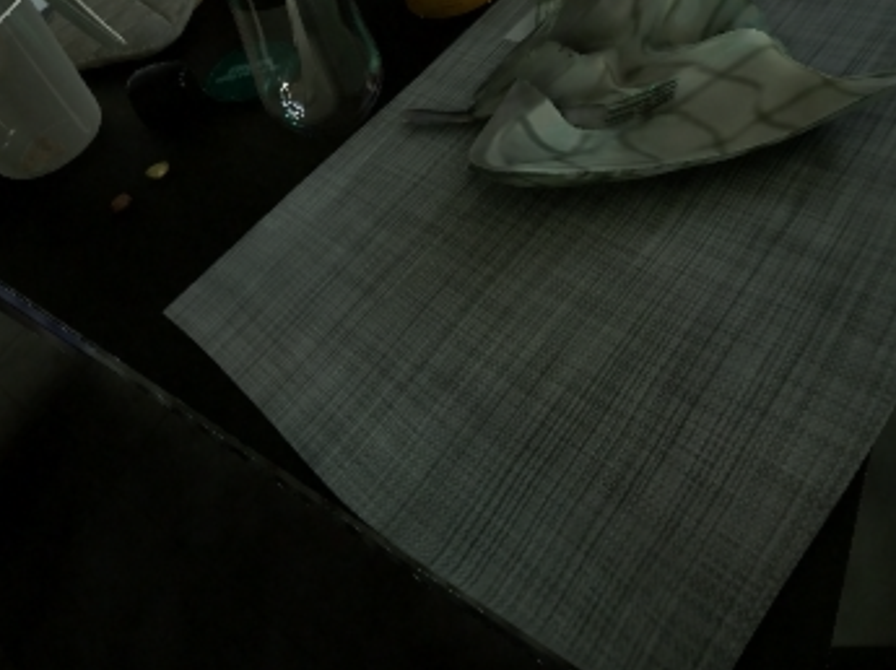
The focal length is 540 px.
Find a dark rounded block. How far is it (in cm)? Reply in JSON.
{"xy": [172, 92], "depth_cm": 43.6}
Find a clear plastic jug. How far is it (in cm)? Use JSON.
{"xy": [6, 66], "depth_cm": 39.5}
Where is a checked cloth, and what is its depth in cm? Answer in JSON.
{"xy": [653, 29], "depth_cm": 33.6}
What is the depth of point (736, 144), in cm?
28.1
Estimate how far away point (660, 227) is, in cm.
28.8
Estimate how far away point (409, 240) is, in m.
0.327
